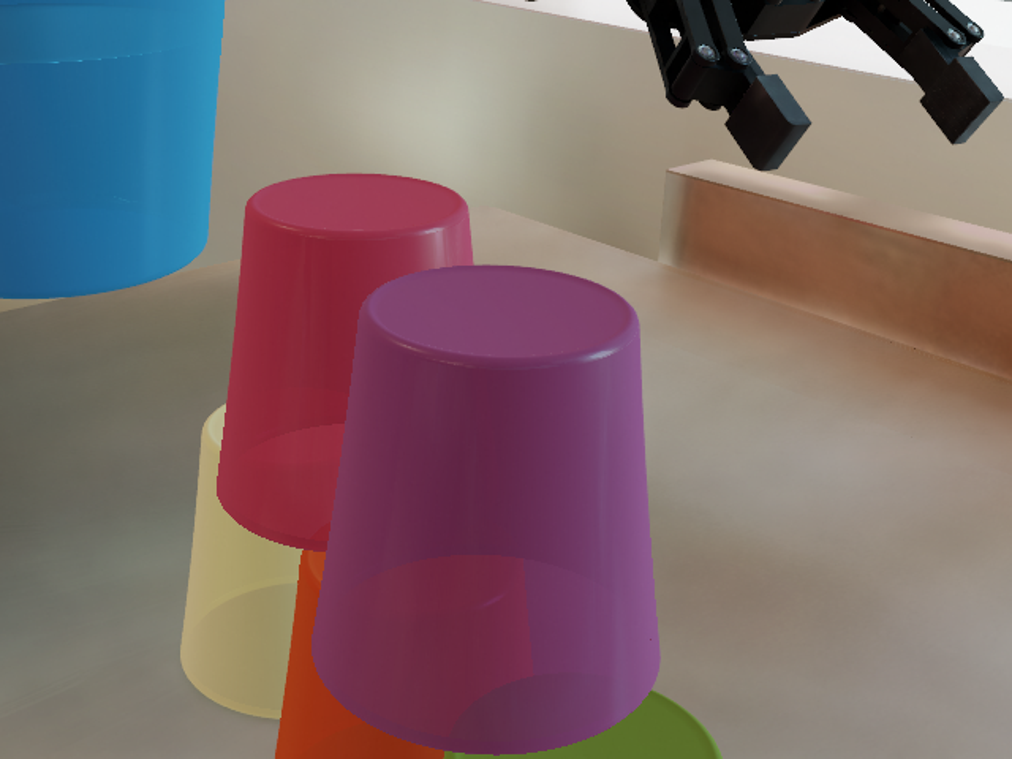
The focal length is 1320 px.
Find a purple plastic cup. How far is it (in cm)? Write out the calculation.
Location: (524, 524)
Endpoints: (463, 265), (492, 753)
Size in the image = sqrt((492 - 463)^2 + (753 - 265)^2) = 489 px
Real size: about 10.1 cm
Depth = focal length * real size / size in the image = 1320 * 10.1 / 489 = 27.3 cm
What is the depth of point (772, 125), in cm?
34.7
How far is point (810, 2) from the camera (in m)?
0.392
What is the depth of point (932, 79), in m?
0.395
